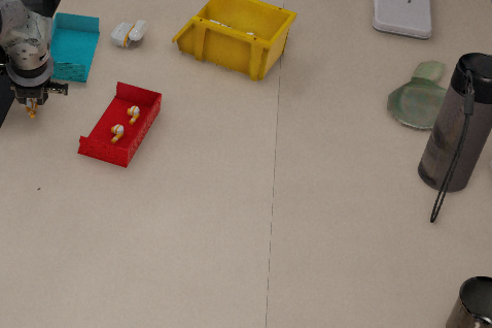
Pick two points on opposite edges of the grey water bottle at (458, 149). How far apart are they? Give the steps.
Real span ~ 7.0 cm
Endpoints: (429, 137), (478, 158)
Span in the image = sqrt((478 - 429)**2 + (158 - 137)**2) = 53 px
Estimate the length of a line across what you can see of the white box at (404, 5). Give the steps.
Real span ~ 10.6 cm
Endpoints: (373, 4), (430, 6)
Span in the image = sqrt((430 - 373)**2 + (6 - 4)**2) = 57 px
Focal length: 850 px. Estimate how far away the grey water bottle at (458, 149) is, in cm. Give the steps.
Depth = focal length * real span / span in the image = 850 * 7.0 / 53 = 112.3 cm
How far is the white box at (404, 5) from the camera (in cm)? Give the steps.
Depth = focal length * real span / span in the image = 850 * 10.6 / 57 = 158.1 cm
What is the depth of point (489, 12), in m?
1.615
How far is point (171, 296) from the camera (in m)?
1.019
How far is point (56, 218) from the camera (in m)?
1.106
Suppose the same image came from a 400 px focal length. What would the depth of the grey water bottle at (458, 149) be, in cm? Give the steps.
Depth = focal length * real span / span in the image = 400 * 7.0 / 53 = 52.8 cm
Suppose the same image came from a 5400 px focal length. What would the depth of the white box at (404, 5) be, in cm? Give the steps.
Depth = focal length * real span / span in the image = 5400 * 10.6 / 57 = 1004.2 cm
